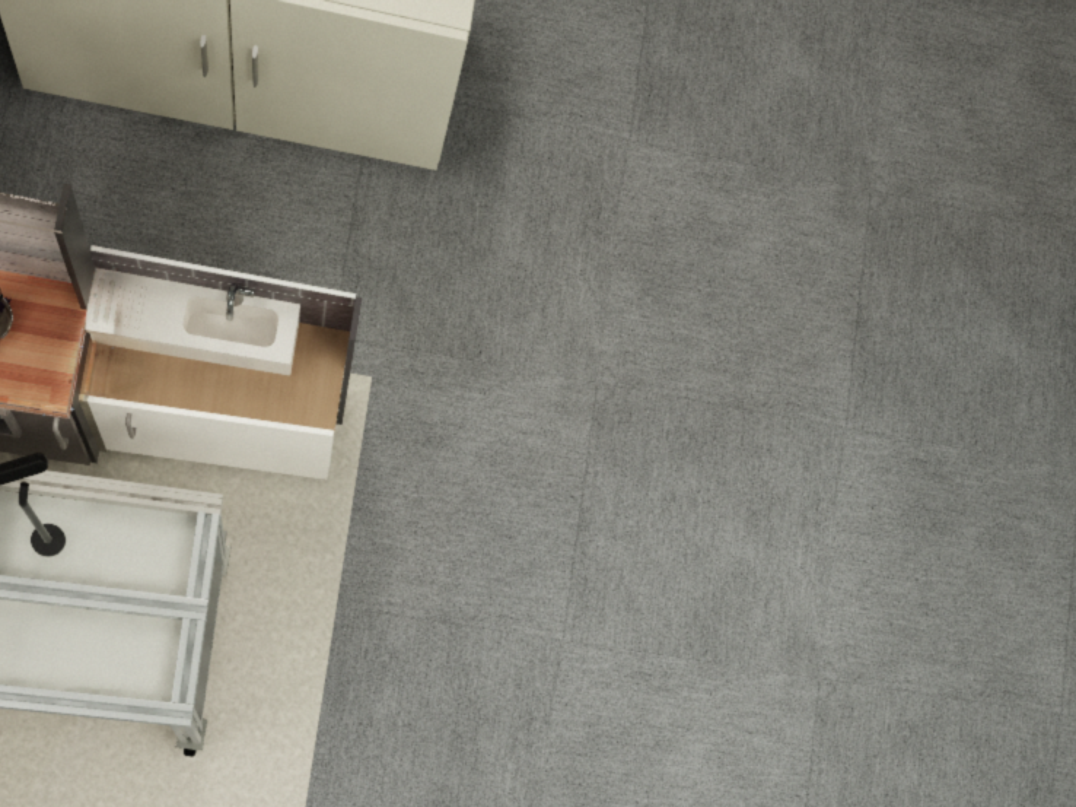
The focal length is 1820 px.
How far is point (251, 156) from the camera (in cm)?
405.9
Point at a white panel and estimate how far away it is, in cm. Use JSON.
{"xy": [134, 425], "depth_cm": 361.2}
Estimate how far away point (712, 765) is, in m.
4.081
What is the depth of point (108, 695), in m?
3.305
